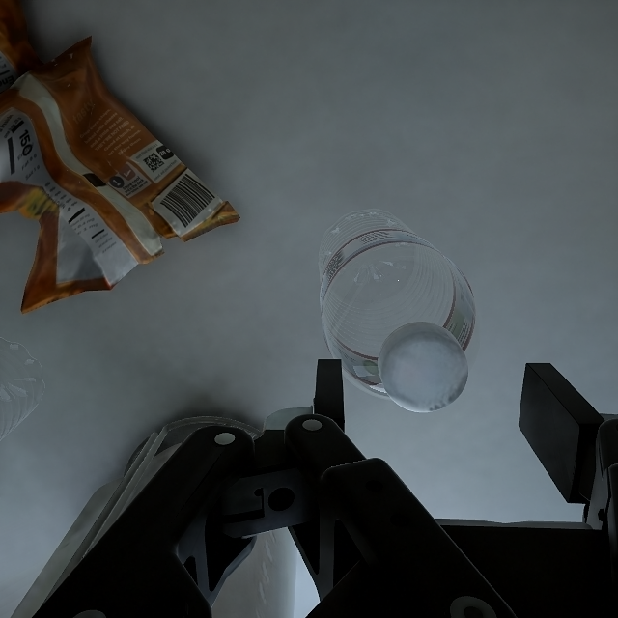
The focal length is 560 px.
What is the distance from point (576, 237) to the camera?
1.173ft

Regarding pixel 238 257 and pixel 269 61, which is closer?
pixel 269 61

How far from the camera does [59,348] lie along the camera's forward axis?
1.270 feet

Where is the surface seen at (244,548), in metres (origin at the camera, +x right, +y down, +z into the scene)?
(-0.013, 0.050, 0.117)

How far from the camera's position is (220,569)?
11.1 cm

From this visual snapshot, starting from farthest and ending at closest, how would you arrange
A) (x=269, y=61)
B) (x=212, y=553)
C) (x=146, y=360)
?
1. (x=146, y=360)
2. (x=269, y=61)
3. (x=212, y=553)

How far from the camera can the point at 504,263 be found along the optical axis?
0.363 m

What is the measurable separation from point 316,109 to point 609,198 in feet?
0.632

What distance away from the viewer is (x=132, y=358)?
0.388 m

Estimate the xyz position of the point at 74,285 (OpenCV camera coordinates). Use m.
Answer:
(-0.132, -0.013, 0.314)

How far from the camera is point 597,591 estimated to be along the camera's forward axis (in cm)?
8.0

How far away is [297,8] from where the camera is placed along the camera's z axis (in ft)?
1.065

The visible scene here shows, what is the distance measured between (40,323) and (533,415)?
33.7cm

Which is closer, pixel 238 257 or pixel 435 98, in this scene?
pixel 435 98

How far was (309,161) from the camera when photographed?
1.143 ft

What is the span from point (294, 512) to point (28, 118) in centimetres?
26.0

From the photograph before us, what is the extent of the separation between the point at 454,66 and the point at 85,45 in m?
0.216
